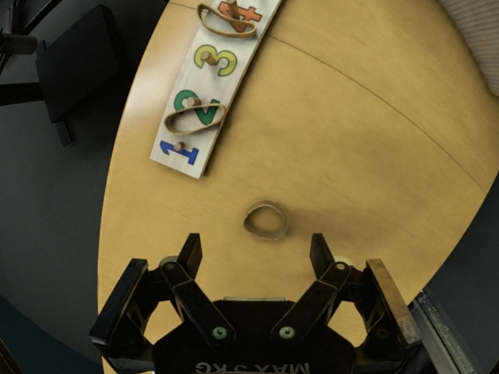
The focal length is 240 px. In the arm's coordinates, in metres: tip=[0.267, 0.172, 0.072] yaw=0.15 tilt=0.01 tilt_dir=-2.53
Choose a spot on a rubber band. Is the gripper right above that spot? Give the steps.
Rubber band: at (170, 129)
Where the gripper would land: (257, 203)
Error right in the image: about -0.075 m
Error up in the image: about 0.079 m
Image right, in the arm's axes = (cos(yaw), sin(yaw)) = (cos(0.15), sin(0.15)) = (0.989, 0.149)
Image up, in the arm's axes = (-sin(yaw), cos(yaw)) = (-0.149, 0.989)
Move = error right * image right + error up * image up = -0.075 * (0.989, 0.149) + 0.079 * (-0.149, 0.989) = (-0.086, 0.067) m
Goal = tip + move = (0.267, 0.172) + (-0.086, 0.067) = (0.181, 0.239) m
Length of the move = sqrt((-0.086)^2 + 0.067^2) = 0.109 m
Lined up (within 0.02 m)? 0.109 >= 0.02, so no
